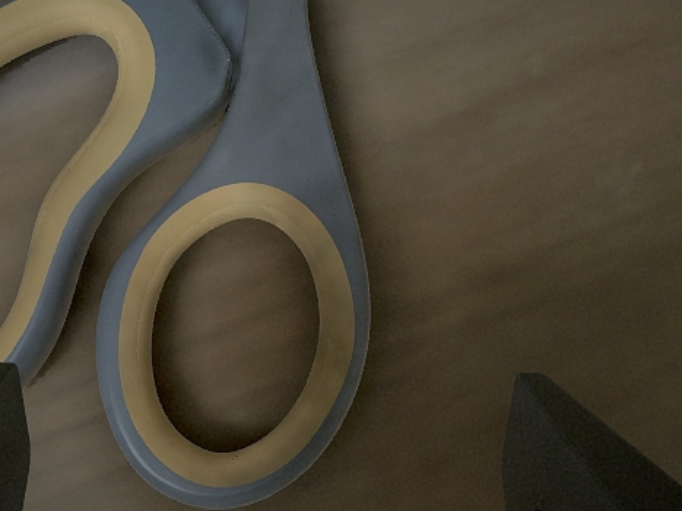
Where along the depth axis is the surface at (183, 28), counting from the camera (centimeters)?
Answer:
16.2
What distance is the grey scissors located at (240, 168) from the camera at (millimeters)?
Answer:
161
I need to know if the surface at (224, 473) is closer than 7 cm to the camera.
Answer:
No
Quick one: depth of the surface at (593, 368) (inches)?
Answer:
6.8
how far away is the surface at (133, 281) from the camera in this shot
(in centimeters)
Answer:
15.8
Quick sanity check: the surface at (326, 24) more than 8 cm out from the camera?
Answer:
Yes
